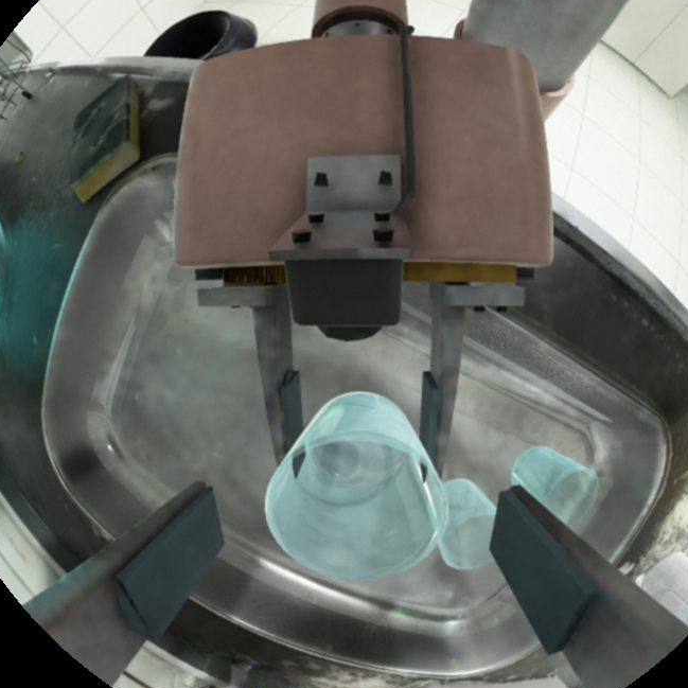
### How far to go forward till I'm level with the glass seen at x=383, y=531 in cm? Round it. Digits only.
4

### How far to go forward till I'm level with the steel sink seen at x=95, y=302 in cm? Round it. Digits only.
14

### How far to go forward till I'm level with pixel x=121, y=530 in cm? Round it. Digits only.
11

### How far to go forward till I'm level with pixel x=422, y=300 in cm? Round it. Digits only.
14

### Which way should I jog the tool to line it up with the steel sink seen at x=95, y=302, left or right?
left

